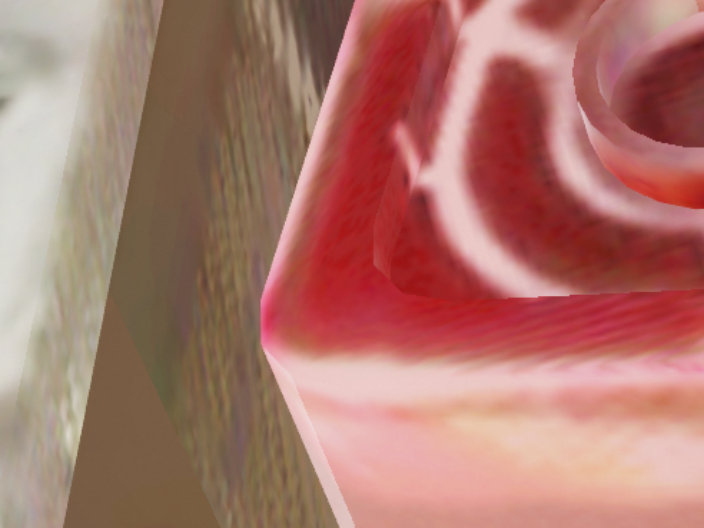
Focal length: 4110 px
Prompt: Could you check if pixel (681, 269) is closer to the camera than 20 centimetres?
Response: No.

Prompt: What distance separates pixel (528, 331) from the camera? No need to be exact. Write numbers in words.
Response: Forty-eight centimetres.

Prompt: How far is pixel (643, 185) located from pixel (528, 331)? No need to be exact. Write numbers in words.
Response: Three centimetres.

